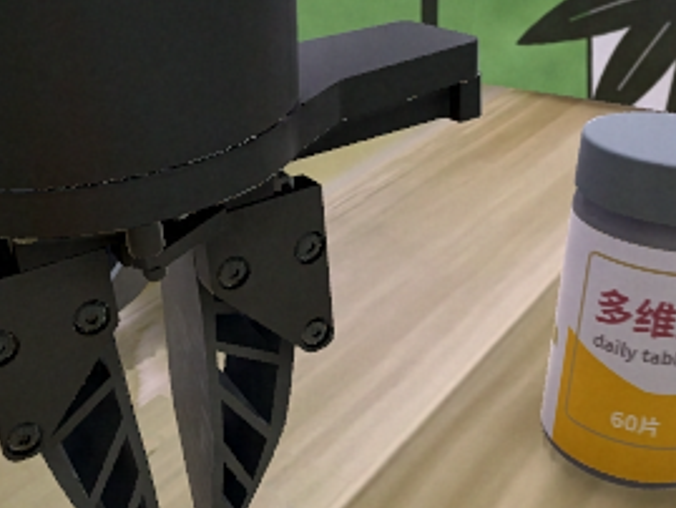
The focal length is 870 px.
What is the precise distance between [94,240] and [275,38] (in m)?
0.041

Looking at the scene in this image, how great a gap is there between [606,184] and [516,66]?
47.2cm

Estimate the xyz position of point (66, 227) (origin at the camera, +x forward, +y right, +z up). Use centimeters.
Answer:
(11.6, -3.7, 0.4)

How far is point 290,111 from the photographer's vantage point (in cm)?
13.5

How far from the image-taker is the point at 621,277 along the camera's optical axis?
0.856 feet

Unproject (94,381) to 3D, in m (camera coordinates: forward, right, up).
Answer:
(0.152, -0.043, -0.022)

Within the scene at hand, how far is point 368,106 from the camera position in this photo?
154mm

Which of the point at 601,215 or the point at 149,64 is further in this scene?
the point at 601,215

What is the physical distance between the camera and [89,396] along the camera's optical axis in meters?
0.150

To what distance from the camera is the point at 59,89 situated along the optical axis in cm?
10.7

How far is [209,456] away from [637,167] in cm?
14.4

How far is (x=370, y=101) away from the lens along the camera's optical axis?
0.504 ft

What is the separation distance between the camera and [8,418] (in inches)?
5.33

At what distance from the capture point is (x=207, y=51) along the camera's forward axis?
11.3 cm

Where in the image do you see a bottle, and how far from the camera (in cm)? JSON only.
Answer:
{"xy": [634, 277], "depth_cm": 25.9}

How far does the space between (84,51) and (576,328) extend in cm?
20.7
